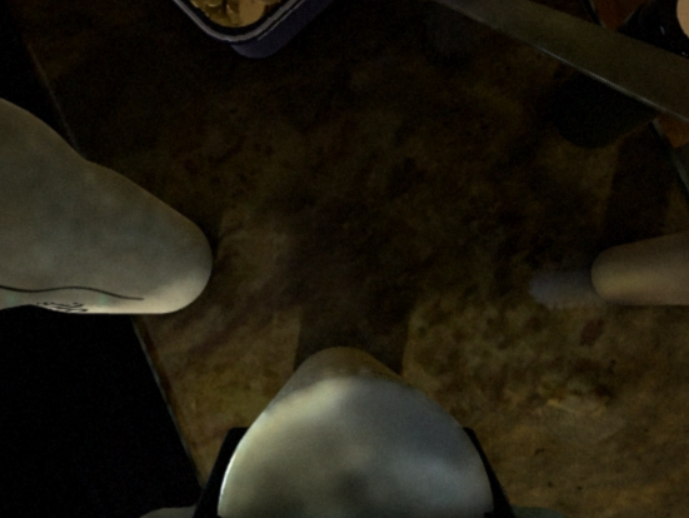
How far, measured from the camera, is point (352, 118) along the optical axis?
0.891 ft

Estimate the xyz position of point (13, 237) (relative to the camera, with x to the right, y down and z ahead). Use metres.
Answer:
(-0.068, -0.004, 0.103)

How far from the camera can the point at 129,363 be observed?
0.248m

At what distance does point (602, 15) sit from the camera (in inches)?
10.90

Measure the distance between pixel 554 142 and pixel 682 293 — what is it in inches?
4.22

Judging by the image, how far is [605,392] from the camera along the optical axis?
0.260 meters

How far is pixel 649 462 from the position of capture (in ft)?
0.842

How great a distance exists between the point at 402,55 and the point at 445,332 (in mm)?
151

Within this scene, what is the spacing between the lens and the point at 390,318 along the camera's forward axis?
261mm

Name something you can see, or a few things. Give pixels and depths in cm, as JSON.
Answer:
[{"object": "light tan cylinder", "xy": [683, 258], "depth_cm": 19.5}, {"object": "long metal utensil", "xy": [577, 36], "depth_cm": 17.2}]

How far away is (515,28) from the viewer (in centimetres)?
17.7

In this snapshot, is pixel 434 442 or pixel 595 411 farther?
pixel 595 411

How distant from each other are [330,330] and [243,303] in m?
0.048

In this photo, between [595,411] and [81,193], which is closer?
[81,193]

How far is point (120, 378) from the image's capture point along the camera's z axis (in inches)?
9.62

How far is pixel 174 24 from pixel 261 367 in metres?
0.191

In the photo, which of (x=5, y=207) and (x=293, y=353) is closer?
(x=5, y=207)

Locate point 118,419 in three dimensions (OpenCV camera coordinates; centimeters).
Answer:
(-11.0, 7.8, 24.2)
